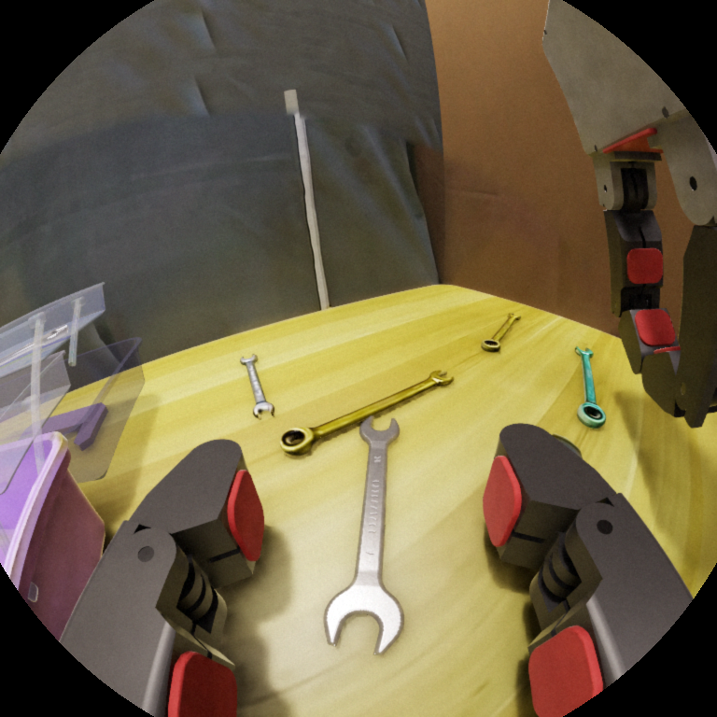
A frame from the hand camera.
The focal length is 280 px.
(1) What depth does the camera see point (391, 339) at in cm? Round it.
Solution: 34
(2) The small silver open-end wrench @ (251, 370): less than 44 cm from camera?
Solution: Yes
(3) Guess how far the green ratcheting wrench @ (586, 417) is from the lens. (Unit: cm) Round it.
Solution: 17
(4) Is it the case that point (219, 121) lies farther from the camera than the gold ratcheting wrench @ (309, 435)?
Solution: Yes
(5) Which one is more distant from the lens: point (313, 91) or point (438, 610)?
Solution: point (313, 91)
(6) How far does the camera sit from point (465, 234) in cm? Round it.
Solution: 54
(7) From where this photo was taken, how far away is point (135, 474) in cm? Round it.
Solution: 15
